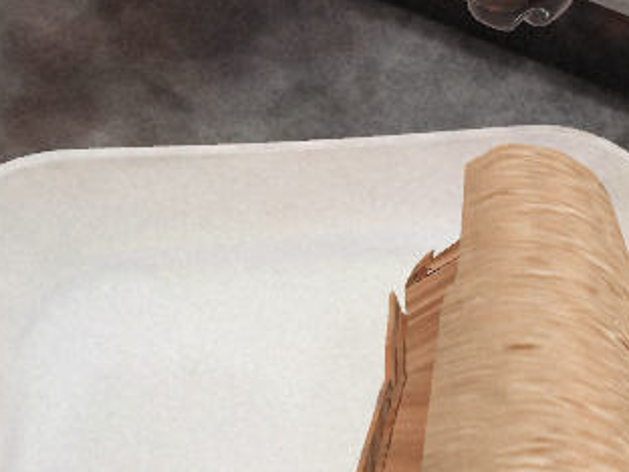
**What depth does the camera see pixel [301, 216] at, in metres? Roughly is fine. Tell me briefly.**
Pixel [301, 216] sits 0.31 metres from the camera.

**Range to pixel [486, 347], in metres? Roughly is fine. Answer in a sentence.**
From the viewpoint of this photo, pixel [486, 347] is 0.13 metres away.

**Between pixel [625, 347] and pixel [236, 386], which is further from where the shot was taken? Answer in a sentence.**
Of pixel [236, 386] and pixel [625, 347], the camera is farther from pixel [236, 386].

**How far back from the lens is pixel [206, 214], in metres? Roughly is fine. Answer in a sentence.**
Relative to the camera, pixel [206, 214] sits at a depth of 0.31 metres.

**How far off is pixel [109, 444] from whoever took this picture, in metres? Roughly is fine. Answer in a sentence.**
The estimated depth of pixel [109, 444] from the camera is 0.32 metres.

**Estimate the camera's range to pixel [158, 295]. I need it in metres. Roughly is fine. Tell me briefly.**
The image puts pixel [158, 295] at a depth of 0.34 metres.

